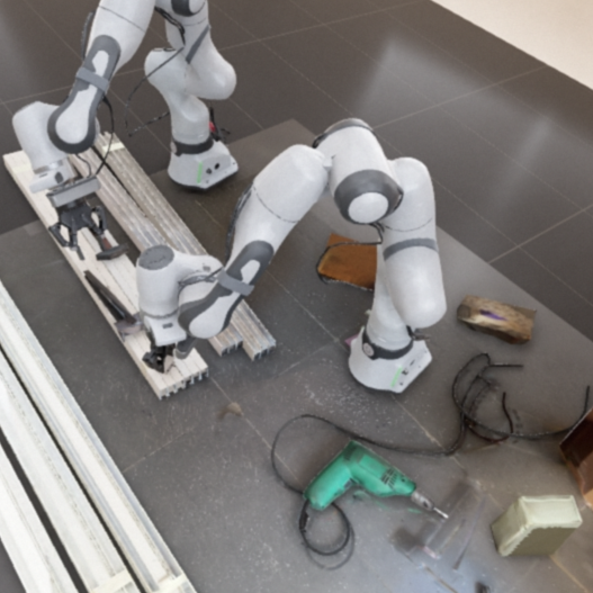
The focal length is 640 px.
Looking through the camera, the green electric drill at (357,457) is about 1.4 m away.
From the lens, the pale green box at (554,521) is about 1.3 m away.
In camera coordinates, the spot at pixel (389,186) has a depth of 1.1 m.
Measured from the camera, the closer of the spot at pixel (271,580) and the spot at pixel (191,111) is the spot at pixel (271,580).
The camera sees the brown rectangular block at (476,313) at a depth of 1.8 m.
